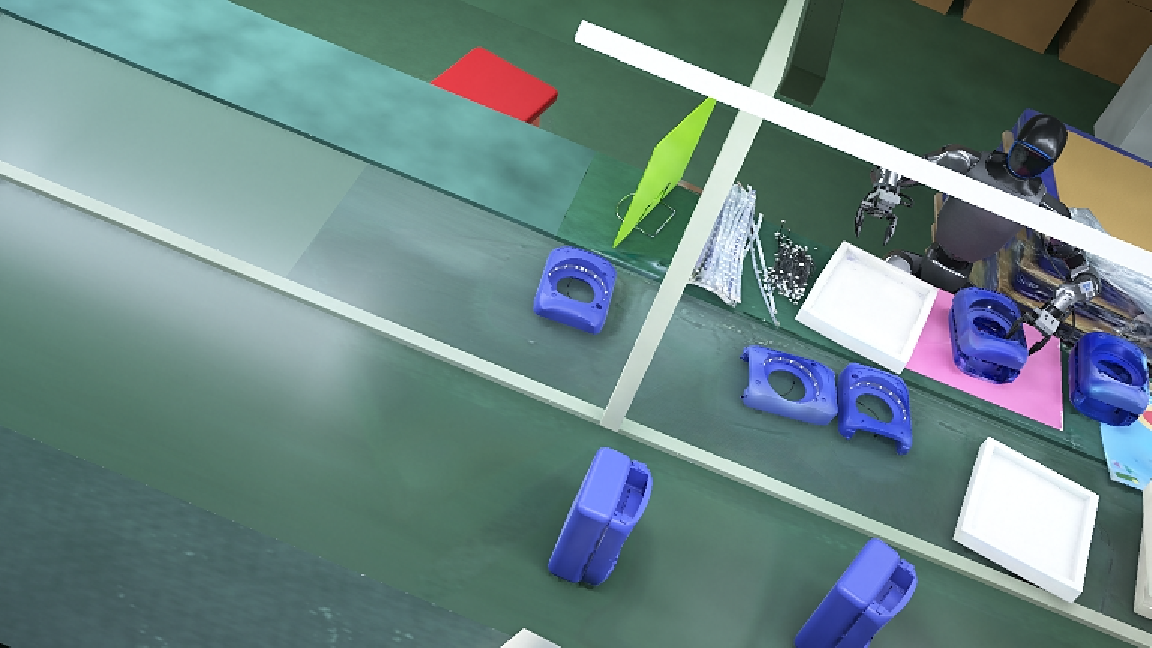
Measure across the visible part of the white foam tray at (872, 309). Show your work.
Physical span: about 29.0 cm
Edge pixels: (817, 279), (920, 332)
Span in the image = sqrt((920 - 817)^2 + (332 - 279)^2) = 116 px
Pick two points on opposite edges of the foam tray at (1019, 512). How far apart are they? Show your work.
Physical span: about 29.2 cm
Edge pixels: (969, 487), (1088, 551)
Span in the image = sqrt((1088 - 969)^2 + (551 - 487)^2) = 135 px
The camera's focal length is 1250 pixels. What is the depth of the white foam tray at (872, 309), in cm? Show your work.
Depth = focal length * physical span / span in the image = 1250 * 29.0 / 116 = 312.5 cm
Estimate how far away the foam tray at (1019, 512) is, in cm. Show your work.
Depth = focal length * physical span / span in the image = 1250 * 29.2 / 135 = 270.4 cm
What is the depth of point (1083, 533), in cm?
282.7
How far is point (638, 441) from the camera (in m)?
2.722
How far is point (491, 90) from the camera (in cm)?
368.8
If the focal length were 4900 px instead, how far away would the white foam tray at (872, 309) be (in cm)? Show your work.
Depth = focal length * physical span / span in the image = 4900 * 29.0 / 116 = 1225.0 cm
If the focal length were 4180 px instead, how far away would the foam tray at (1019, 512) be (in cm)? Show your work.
Depth = focal length * physical span / span in the image = 4180 * 29.2 / 135 = 904.1 cm
